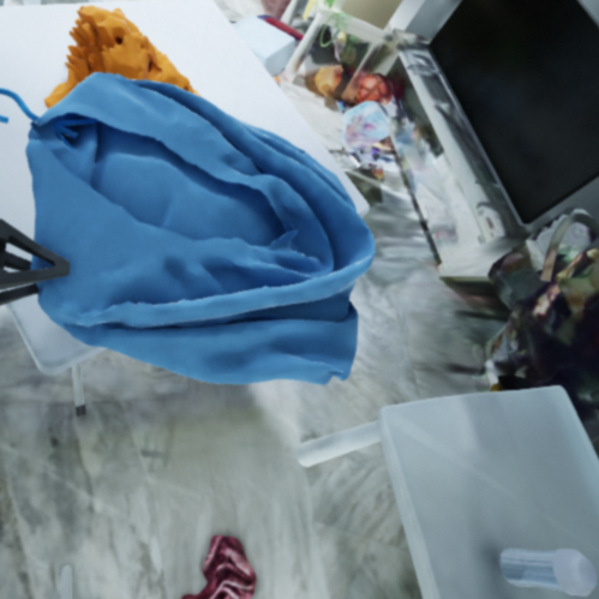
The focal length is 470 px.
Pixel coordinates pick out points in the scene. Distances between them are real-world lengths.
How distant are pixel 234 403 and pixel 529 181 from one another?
1.455 metres

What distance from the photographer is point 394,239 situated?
2202 mm

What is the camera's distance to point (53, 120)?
1.718 ft

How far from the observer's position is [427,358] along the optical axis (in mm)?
1974

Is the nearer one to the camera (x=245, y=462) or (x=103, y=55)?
(x=103, y=55)

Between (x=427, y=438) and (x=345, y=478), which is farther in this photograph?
(x=345, y=478)

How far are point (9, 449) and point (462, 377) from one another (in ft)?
5.316

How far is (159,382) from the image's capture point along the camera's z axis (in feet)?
4.790

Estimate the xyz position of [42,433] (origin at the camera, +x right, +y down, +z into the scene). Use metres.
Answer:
(-0.687, 0.353, 1.271)

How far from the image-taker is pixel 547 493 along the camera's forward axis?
1.313m

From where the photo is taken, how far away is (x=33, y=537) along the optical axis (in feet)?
3.869

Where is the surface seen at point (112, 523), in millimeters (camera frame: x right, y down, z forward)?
(-486, 572, 1263)

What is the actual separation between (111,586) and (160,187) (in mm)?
1079

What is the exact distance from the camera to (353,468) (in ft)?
5.334

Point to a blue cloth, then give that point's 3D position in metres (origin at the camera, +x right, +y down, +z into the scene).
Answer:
(198, 261), at (-0.130, -0.051, 0.595)

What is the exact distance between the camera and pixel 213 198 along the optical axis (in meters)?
0.647

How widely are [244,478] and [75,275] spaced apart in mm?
1122

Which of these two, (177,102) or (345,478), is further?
(345,478)
